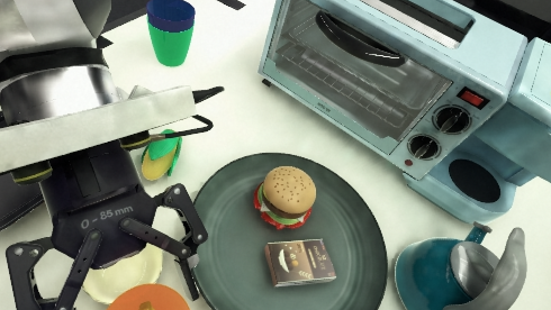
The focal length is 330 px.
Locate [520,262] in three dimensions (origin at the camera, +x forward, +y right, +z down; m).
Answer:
(0.344, 0.239, 0.106)

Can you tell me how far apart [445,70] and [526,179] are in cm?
25.4

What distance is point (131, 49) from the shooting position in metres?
0.577

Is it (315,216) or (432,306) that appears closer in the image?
(432,306)

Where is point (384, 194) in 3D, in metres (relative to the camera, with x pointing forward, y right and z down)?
(0.522, 0.166, 0.062)

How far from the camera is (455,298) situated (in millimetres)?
373

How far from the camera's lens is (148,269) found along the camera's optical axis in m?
0.358

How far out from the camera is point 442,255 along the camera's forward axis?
398 mm

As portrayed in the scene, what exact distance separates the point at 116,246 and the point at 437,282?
34.5 centimetres

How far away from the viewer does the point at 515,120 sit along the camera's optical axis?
15.51 inches

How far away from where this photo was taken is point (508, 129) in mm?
403

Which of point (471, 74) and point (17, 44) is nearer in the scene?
point (17, 44)

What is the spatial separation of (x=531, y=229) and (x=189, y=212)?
0.555 meters

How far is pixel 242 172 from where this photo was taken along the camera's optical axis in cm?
45.9

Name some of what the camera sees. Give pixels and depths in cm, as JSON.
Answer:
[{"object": "teal toy kettle", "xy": [431, 289], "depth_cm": 38.8}, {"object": "blue cup", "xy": [163, 7], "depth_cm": 54.2}, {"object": "small brown box", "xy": [295, 261], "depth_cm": 38.9}, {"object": "green cup", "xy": [165, 45], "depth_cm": 52.5}, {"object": "light blue appliance", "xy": [378, 25], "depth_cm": 41.8}, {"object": "toy burger", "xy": [272, 200], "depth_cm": 39.2}]

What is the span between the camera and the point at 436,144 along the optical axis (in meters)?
0.465

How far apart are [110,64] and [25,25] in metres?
0.402
